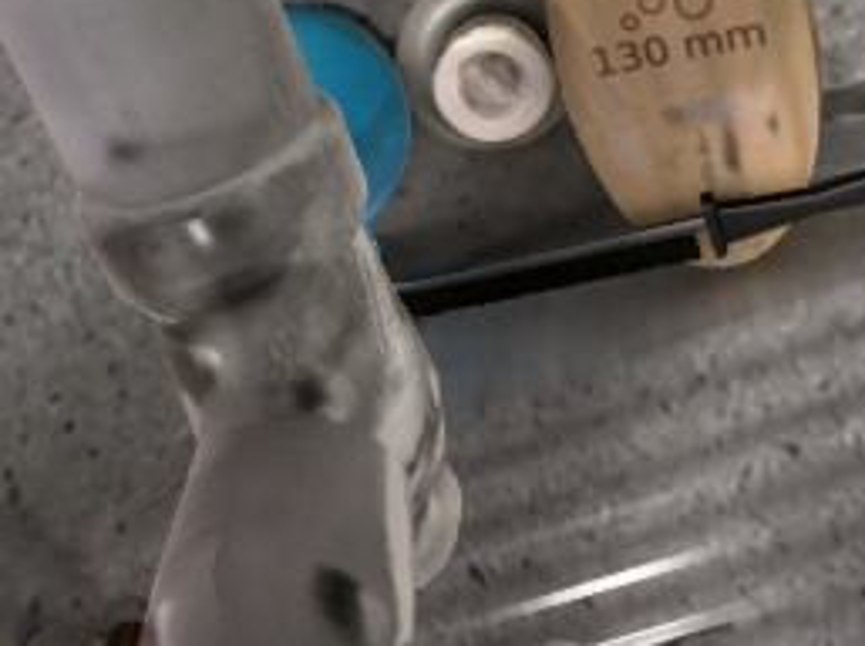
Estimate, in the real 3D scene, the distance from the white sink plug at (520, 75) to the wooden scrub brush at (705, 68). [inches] Best guess: 2.4 in.
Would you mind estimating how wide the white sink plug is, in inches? Somewhere near 1.4 in.
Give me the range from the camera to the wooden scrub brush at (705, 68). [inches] 14.9 in.
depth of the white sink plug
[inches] That's 16.4 in.
